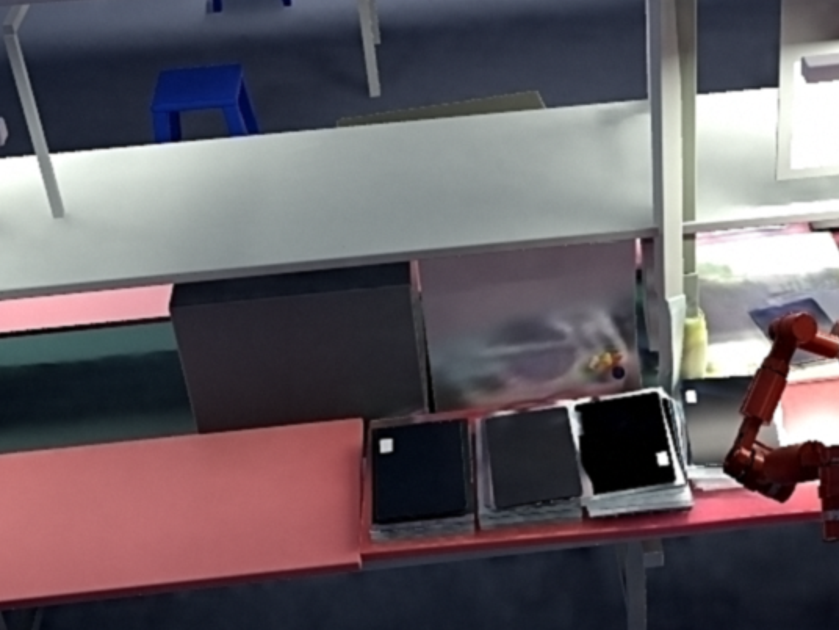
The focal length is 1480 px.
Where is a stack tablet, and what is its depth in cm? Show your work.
Location: (612, 467)
Edges: (579, 450), (669, 434)
Size in pixels = √((669 − 579)² + (450 − 434)²) = 91 px
Physical size ≈ 18.4 cm
Distance = focal length × physical size ÷ size in pixels = 1480 × 18.4 ÷ 91 = 299.3 cm
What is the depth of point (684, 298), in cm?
305.0
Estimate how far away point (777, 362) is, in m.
2.669
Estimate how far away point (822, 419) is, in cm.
310.0
